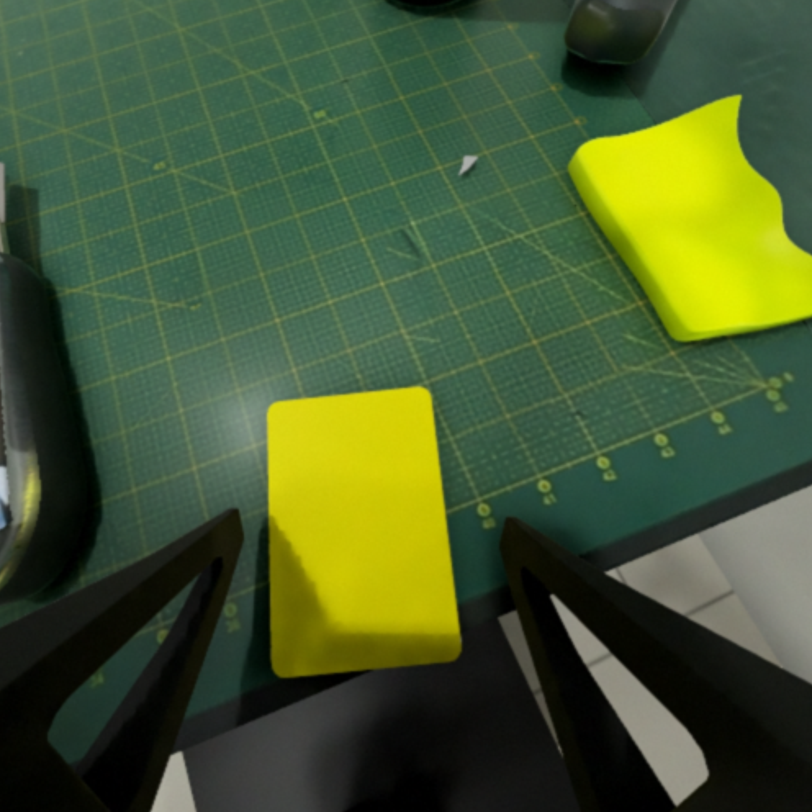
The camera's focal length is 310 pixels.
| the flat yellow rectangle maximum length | 3.8 inches. |
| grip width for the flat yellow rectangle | 2.6 inches. |
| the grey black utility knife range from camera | 4.0 inches. |
